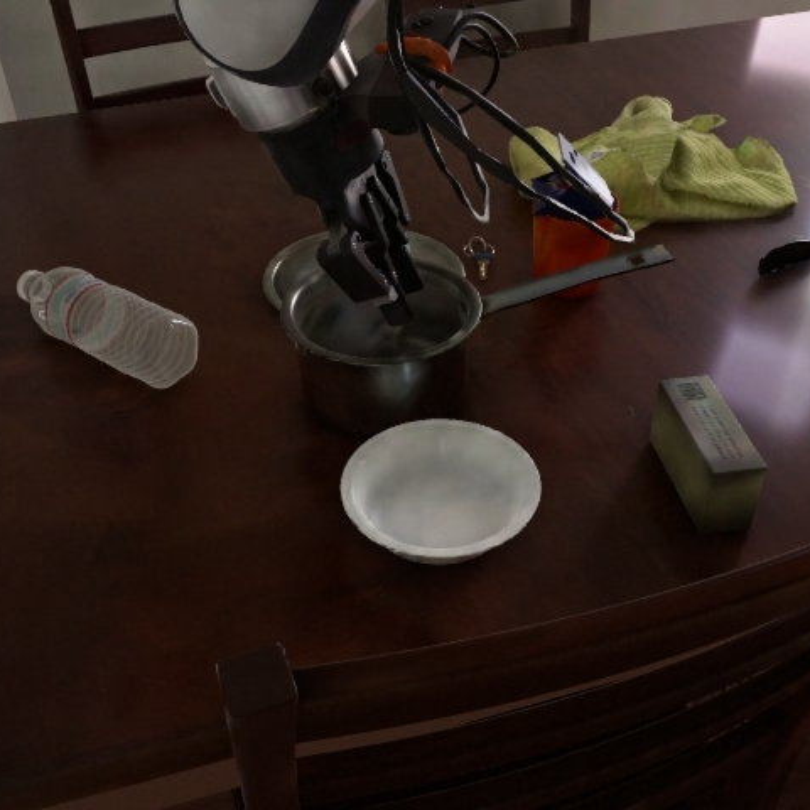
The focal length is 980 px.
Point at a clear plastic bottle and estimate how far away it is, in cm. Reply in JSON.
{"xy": [54, 302], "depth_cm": 83.1}
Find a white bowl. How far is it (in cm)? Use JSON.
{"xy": [424, 496], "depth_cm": 70.1}
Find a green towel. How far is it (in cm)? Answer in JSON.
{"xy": [670, 179], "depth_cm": 101.7}
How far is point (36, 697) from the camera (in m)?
0.58
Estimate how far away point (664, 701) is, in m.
0.52
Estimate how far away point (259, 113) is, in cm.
62.5
